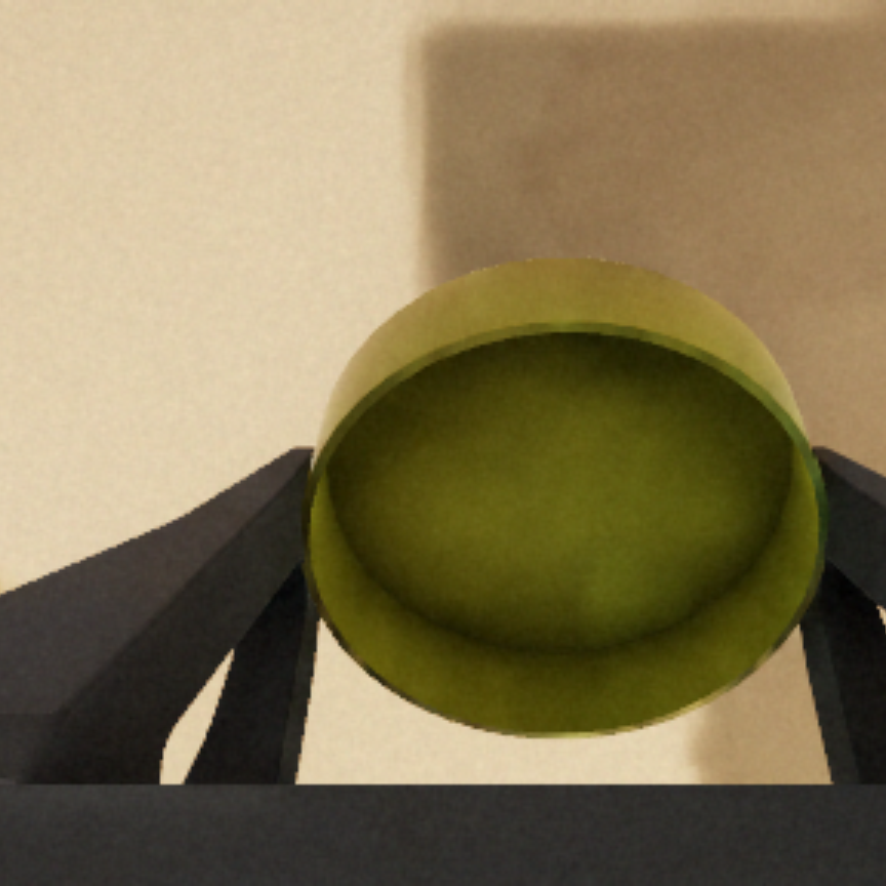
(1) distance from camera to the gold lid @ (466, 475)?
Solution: Maybe 14.2cm.
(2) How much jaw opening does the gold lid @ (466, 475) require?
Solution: The gold lid @ (466, 475): about 5.8cm.
